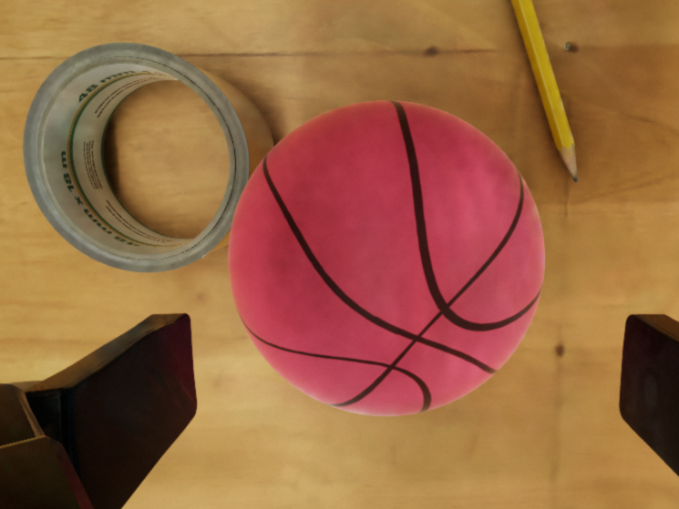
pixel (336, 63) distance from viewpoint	24.7cm
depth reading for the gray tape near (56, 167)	22.4cm
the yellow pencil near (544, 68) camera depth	23.2cm
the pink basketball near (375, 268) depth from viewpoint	14.2cm
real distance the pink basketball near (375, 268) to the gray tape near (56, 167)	15.6cm
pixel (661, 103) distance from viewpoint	23.7cm
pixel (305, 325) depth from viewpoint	15.3cm
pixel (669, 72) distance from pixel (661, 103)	1.5cm
